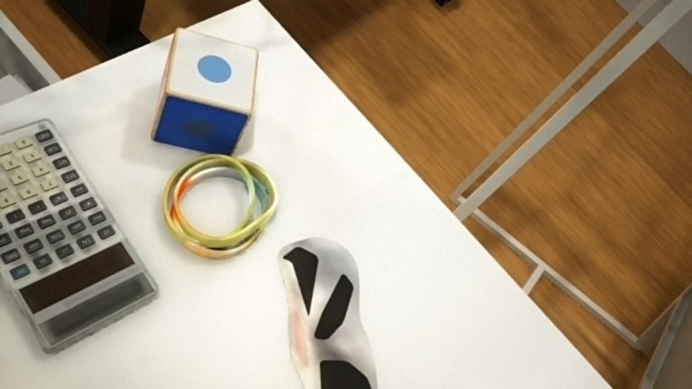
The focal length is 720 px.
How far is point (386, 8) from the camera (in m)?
1.805
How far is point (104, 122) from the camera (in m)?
0.475
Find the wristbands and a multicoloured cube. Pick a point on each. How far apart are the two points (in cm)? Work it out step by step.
Wristbands: pixel (228, 169), depth ~ 48.1 cm
Multicoloured cube: pixel (193, 116), depth ~ 45.6 cm
Difference in the image plane ~ 3.8 cm
Depth difference = 48.1 - 45.6 = 2.5 cm
Distance = sqrt(difference in the image plane**2 + depth difference**2) = sqrt(3.8**2 + 2.5**2) = 4.5 cm
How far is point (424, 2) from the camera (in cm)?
187.7
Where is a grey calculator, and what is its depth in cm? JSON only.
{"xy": [43, 211], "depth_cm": 41.9}
